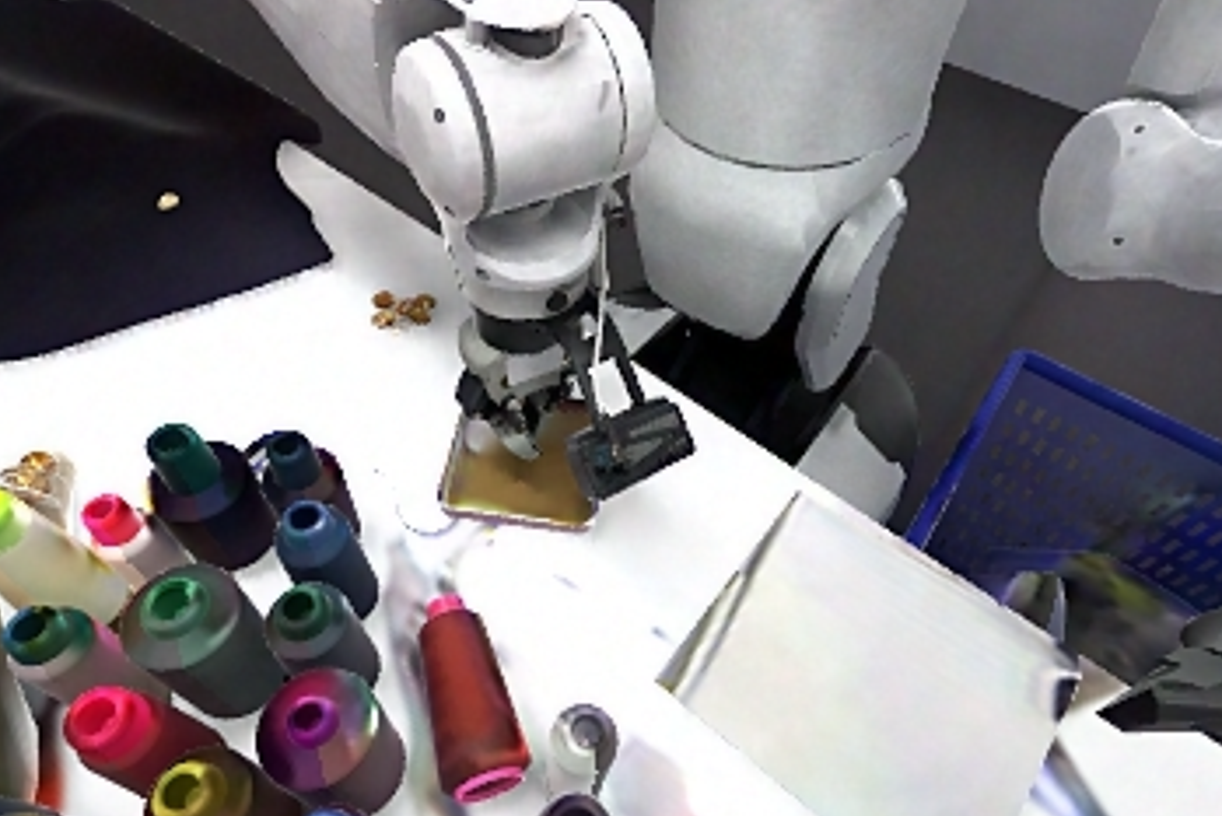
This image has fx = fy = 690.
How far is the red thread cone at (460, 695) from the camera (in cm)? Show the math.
Real span ≈ 11.4 cm
Opposite edges: (429, 603), (493, 794)
Span in the image = √((493 − 429)² + (794 − 603)²) = 201 px
Distance = focal length × real span / span in the image = 690 × 11.4 / 201 = 39.1 cm
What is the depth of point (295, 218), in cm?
67.8
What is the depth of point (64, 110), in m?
0.71
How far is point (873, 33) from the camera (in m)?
0.43
